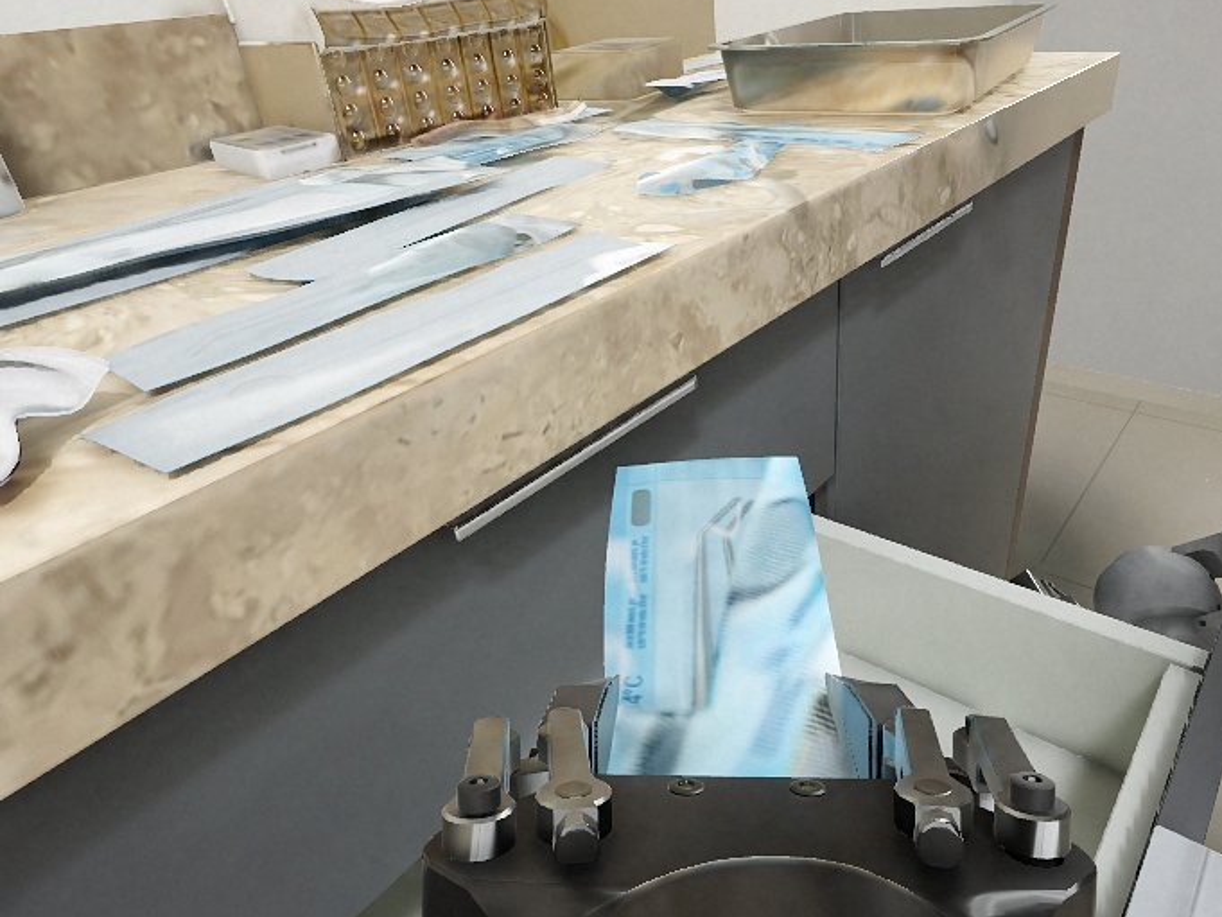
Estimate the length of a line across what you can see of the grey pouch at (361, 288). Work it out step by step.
True size ≈ 20.7 cm
Edge pixels: (119, 375), (558, 218)
Apparent size = √((558 − 119)² + (375 − 218)²) = 466 px
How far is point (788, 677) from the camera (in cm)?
23.1
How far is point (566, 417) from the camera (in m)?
0.33
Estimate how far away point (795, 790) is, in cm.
13.4
